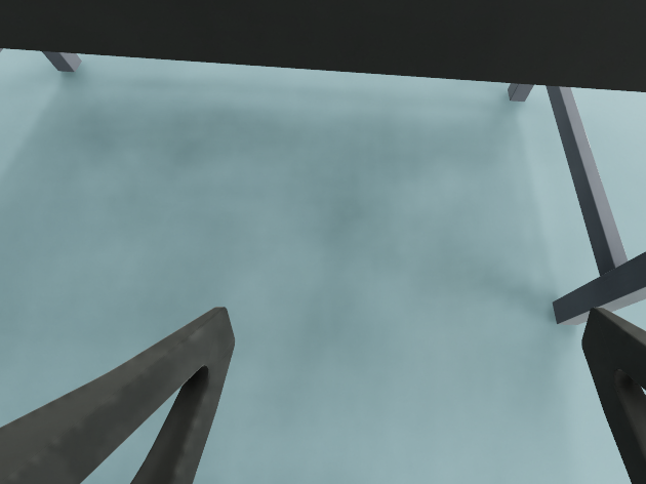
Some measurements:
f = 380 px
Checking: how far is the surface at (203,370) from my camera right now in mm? 105
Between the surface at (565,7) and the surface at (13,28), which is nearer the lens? surface at (565,7)
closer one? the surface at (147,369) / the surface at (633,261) surface at (147,369)
